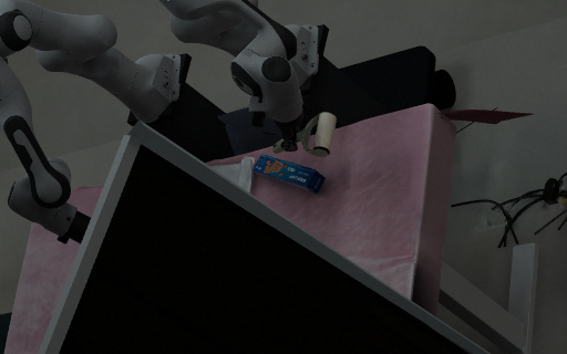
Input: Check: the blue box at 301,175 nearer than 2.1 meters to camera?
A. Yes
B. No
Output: B
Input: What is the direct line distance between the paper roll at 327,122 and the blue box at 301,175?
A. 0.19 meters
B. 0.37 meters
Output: A
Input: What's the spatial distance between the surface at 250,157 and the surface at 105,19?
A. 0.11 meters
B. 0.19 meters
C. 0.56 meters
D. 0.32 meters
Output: C
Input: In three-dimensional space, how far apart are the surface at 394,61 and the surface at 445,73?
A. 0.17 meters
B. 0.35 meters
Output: A
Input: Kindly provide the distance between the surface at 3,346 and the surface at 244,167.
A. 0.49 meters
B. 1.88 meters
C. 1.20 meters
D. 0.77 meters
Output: C
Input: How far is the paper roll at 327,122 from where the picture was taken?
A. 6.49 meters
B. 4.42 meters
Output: B
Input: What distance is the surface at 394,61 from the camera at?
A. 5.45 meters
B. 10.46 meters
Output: A
